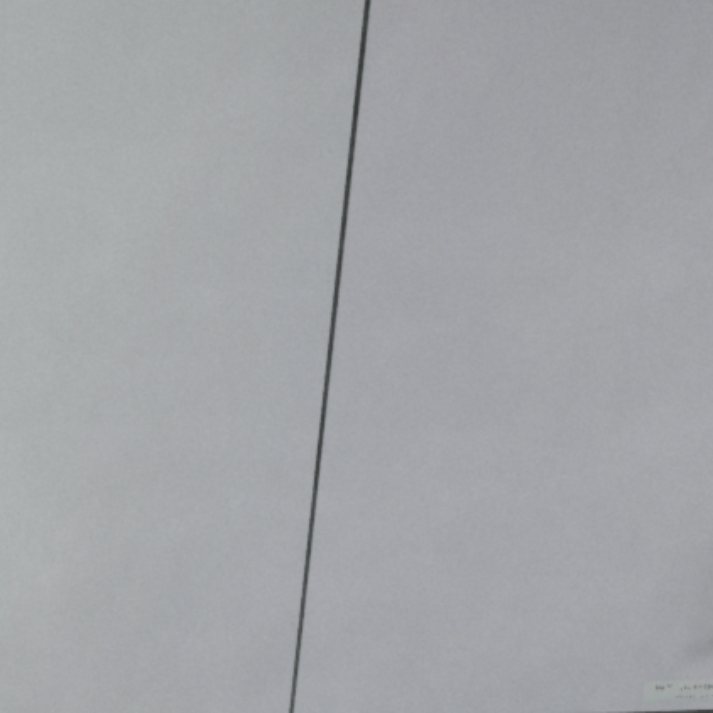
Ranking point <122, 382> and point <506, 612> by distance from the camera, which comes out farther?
point <506, 612>

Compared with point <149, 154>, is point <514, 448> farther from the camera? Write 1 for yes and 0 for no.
1

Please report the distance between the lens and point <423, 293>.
0.884 meters

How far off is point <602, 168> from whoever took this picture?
0.895 meters

